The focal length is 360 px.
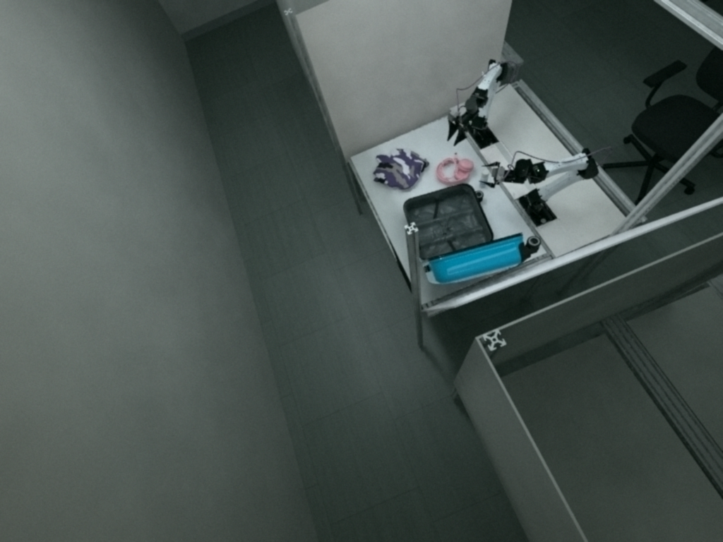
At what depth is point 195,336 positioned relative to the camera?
1.83 m

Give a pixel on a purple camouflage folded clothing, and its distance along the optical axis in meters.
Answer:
(402, 169), 2.201 meters

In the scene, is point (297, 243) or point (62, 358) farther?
point (297, 243)

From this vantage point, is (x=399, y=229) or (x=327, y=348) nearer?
(x=399, y=229)

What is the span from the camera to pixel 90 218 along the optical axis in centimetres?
143.4

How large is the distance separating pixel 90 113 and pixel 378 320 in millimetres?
2062

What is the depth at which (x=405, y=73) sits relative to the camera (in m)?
2.00

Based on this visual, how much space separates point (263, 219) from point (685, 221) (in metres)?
3.27

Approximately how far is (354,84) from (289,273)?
1560mm

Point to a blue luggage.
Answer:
(443, 224)

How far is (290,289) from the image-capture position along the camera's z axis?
9.572ft

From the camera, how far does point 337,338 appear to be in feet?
8.82

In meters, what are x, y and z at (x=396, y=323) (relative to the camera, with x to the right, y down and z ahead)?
(0.257, 0.387, 2.654)

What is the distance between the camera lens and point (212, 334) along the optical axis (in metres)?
2.01

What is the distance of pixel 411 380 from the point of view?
247.9cm

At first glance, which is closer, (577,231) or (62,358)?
(62,358)

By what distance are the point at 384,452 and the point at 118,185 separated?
7.034 ft

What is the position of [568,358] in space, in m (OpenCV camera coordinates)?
(0.955, 0.407, 1.668)

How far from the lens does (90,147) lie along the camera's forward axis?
64.62 inches

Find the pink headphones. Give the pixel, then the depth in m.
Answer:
(464, 170), 2.096 m
